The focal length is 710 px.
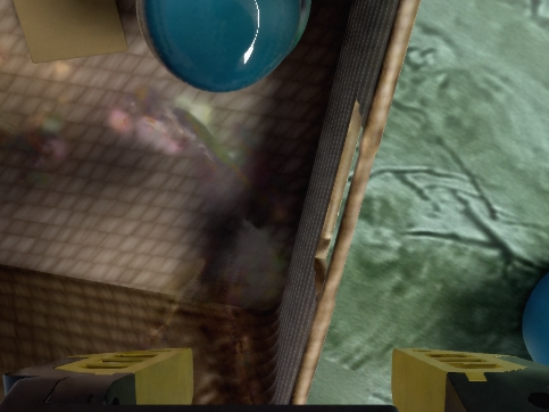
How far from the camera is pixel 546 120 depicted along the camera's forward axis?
1.210 ft

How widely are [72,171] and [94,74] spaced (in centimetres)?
5.5

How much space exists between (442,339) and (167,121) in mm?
209

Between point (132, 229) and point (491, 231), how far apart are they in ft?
0.658

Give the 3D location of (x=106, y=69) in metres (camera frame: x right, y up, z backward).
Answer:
(-0.084, 0.068, -0.354)

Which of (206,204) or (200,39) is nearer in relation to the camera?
(200,39)

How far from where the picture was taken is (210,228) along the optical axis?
0.388 metres

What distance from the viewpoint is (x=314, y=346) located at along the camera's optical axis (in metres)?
0.276

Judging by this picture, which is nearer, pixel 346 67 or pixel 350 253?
pixel 346 67

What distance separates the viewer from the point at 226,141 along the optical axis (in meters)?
0.368

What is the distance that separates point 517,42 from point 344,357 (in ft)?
0.683

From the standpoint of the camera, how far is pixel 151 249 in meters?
0.394

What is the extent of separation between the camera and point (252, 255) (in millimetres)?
395

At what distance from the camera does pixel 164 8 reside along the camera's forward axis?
20.1 centimetres

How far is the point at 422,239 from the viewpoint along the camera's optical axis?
1.307 ft

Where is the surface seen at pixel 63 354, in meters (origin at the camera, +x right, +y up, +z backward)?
(-0.103, -0.072, -0.349)

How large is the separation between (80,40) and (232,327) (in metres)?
0.171

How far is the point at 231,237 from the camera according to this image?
1.280 ft

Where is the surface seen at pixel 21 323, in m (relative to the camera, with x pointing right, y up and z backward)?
(-0.128, -0.059, -0.363)

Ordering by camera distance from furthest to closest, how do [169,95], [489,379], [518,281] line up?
[518,281]
[169,95]
[489,379]

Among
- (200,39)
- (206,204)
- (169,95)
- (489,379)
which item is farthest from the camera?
(206,204)

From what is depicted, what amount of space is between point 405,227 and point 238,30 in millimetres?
220

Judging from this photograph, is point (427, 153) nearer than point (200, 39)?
No
